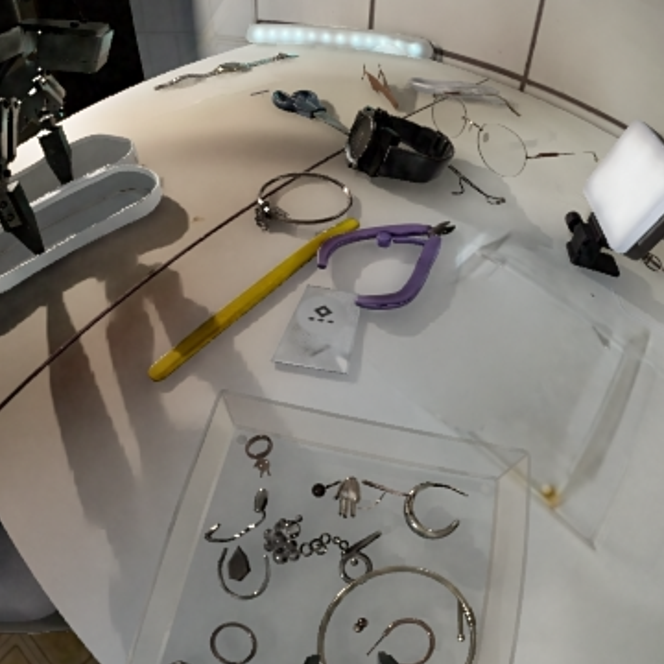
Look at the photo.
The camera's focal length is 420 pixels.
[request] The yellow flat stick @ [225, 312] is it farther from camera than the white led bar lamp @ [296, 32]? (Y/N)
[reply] N
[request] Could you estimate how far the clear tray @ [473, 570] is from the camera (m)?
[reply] The camera is 0.144 metres from the clear tray @ [473, 570].
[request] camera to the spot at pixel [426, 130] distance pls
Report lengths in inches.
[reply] Its depth is about 12.7 inches.
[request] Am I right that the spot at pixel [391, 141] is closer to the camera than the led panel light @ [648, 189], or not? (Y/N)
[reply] N
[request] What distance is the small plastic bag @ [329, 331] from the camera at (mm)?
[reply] Somewhere near 215 millimetres.
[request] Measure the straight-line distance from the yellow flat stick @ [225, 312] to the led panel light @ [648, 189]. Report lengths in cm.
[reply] Roughly 25.5 centimetres.
